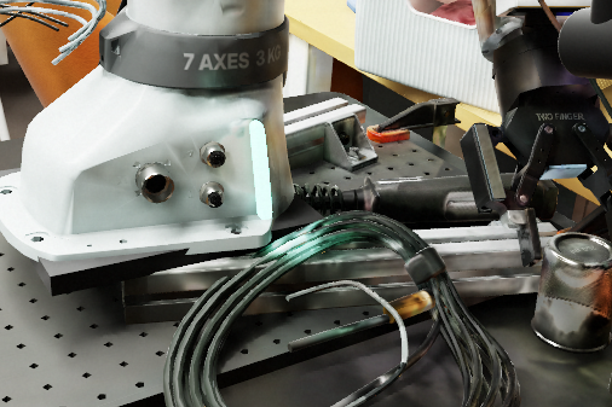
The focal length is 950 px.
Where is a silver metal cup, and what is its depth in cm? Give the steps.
Position in the image: (567, 324)
Edge pixels: (567, 352), (588, 234)
Size in the image = sqrt((588 - 567)**2 + (352 - 234)**2) = 120 px
Physical size ~ 8.7 cm
Depth = focal length * physical size / size in the image = 950 * 8.7 / 120 = 68.9 cm
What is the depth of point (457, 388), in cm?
63.2
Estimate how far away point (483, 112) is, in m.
1.12
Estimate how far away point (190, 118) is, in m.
0.63
